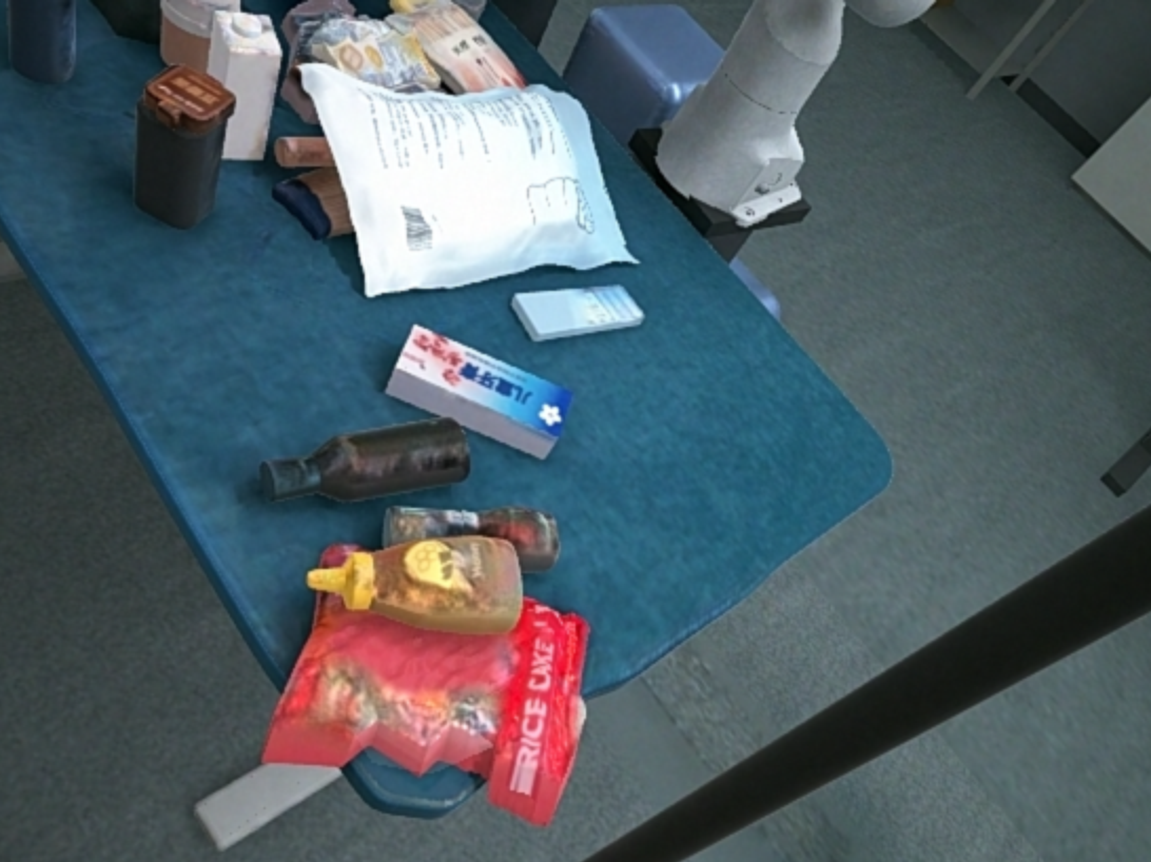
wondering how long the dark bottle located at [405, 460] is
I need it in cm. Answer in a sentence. The physical length of the dark bottle located at [405, 460] comes to roughly 11.6 cm.
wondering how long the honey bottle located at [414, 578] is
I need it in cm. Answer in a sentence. The physical length of the honey bottle located at [414, 578] comes to roughly 10.4 cm.
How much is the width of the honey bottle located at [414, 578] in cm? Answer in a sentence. The width of the honey bottle located at [414, 578] is 6.6 cm.
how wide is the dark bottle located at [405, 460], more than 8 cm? No.
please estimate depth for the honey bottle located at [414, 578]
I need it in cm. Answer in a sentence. Relative to the camera, the honey bottle located at [414, 578] sits at a depth of 63.6 cm.
